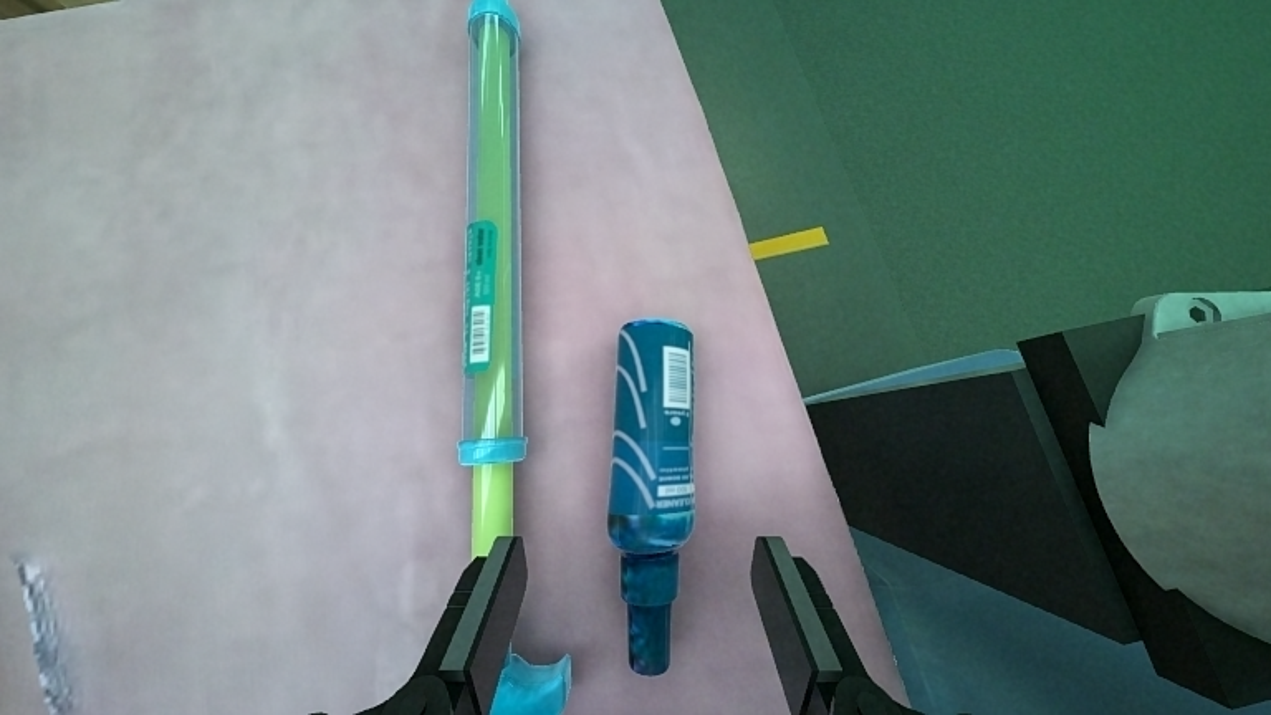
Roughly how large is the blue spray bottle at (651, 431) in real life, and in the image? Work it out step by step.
Real span ≈ 12.4 cm
Endpoints: (651, 319), (651, 605)
Span in the image = 605 - 319 = 286 px
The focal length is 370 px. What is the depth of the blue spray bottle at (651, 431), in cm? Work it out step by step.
Depth = focal length × real span / span in the image = 370 × 12.4 / 286 = 16.0 cm
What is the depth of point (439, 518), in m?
0.194
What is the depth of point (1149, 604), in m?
0.179
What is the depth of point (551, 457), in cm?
20.0
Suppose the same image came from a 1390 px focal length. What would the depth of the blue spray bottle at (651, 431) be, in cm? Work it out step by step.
Depth = focal length × real span / span in the image = 1390 × 12.4 / 286 = 60.3 cm
